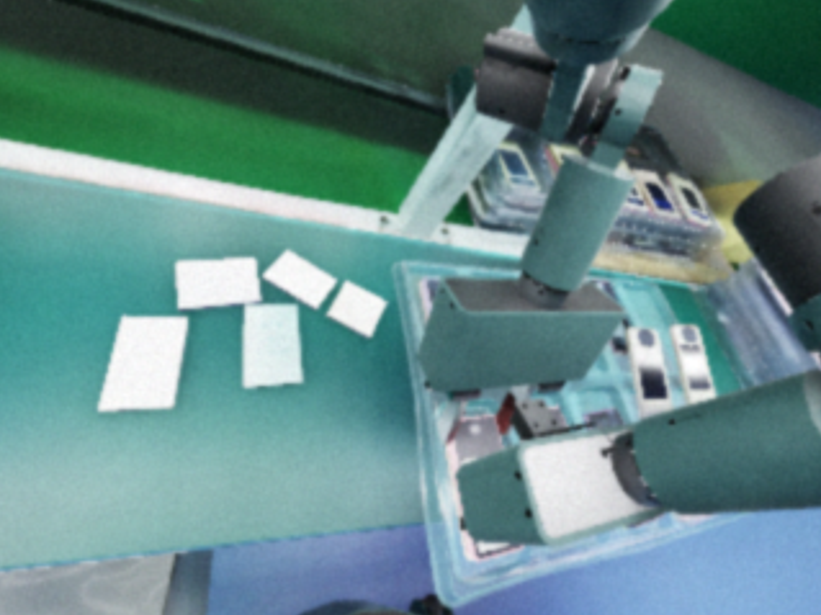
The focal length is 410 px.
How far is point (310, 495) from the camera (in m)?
0.318
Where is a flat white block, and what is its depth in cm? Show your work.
Position in the image: (147, 361)
Opposite edges: (136, 408), (151, 316)
Apparent span = sqrt((151 - 136)^2 + (408 - 316)^2) = 93 px
True span: about 7.3 cm
Distance = focal length * true span / apparent span = 410 * 7.3 / 93 = 32.2 cm
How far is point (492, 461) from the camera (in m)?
0.224
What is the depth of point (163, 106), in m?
0.498
